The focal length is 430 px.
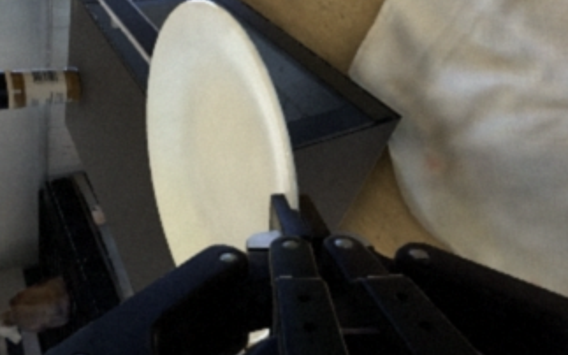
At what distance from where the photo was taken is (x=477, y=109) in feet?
1.142

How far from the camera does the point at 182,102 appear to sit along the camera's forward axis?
255 millimetres

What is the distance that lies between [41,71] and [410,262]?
47.1cm

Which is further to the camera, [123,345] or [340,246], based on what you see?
[340,246]

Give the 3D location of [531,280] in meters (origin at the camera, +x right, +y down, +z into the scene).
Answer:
(0.167, 0.069, 0.351)

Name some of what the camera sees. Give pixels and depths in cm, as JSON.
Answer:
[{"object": "white plate", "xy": [204, 53], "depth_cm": 21.4}, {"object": "spice jar", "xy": [27, 86], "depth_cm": 42.5}]

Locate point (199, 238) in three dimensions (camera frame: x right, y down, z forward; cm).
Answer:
(-5.6, 3.6, 26.4)

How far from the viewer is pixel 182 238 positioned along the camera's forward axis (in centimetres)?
27.4

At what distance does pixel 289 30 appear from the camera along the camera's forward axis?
1.588 ft

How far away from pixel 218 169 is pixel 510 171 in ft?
0.736

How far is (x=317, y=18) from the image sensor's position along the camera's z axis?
450 millimetres

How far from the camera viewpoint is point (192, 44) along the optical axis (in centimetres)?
21.8

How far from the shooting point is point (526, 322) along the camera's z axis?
0.359ft

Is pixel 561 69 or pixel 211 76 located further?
pixel 561 69

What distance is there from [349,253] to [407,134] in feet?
0.922

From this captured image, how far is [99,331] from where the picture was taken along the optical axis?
86 millimetres

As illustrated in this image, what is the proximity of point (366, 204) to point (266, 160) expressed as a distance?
0.908 feet
